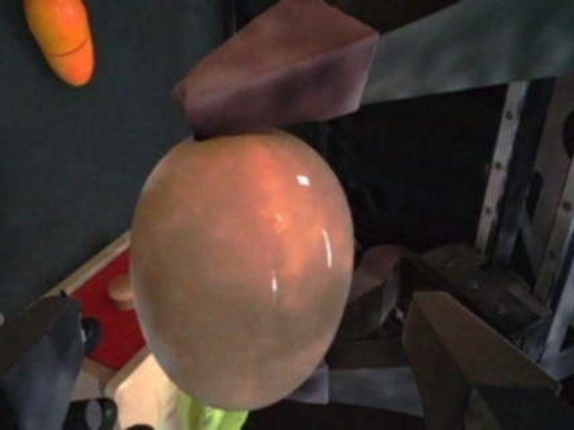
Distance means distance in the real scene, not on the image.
The estimated distance from pixel <97, 309> to pixel <211, 235> is 38 cm.
The distance between the lens and the light brown ovoid near <227, 257> is 10 cm.
Ranking pixel <211, 235> and pixel <143, 122> by depth, the farther comes out as pixel <143, 122>.
Given pixel <401, 53> and pixel <96, 226>, the farther one from the lens is pixel <96, 226>.
Depth comparison of pixel <457, 156> and pixel <261, 26>: the farther is pixel <457, 156>.
